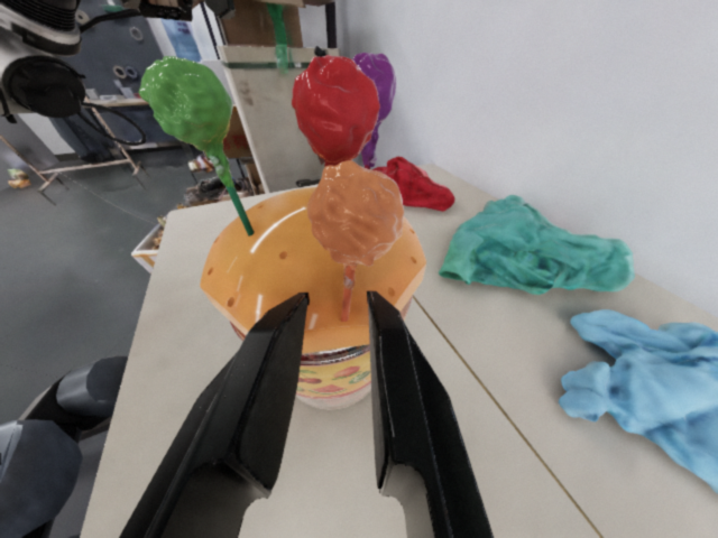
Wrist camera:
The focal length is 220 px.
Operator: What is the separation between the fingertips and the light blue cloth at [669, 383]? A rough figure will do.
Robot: 37 cm
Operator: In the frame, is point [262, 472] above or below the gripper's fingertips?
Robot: Below
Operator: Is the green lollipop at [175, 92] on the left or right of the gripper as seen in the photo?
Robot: Left
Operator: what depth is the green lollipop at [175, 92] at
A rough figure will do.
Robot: 7 cm
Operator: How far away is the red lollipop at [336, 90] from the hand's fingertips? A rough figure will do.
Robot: 7 cm
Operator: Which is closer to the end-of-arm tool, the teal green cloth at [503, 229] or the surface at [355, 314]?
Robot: The surface at [355, 314]
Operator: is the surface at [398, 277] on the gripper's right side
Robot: Yep
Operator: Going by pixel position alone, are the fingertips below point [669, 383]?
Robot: Nope
